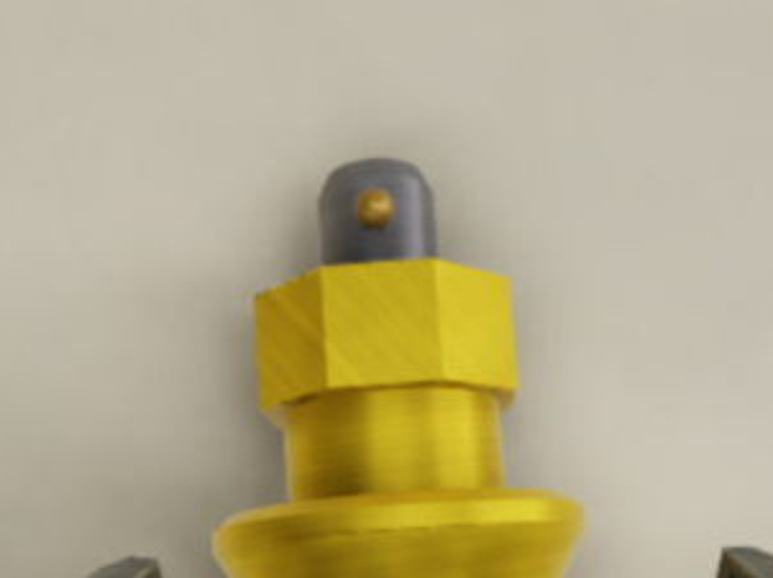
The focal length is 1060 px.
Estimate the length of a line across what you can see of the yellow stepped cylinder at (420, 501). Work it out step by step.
Real size ≈ 3.4 cm
Opposite edges: (286, 484), (586, 524)
Size in pixels = √((586 - 286)² + (524 - 484)²) = 303 px
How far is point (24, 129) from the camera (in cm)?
14.3
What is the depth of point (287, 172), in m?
0.143
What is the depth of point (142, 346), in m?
0.146
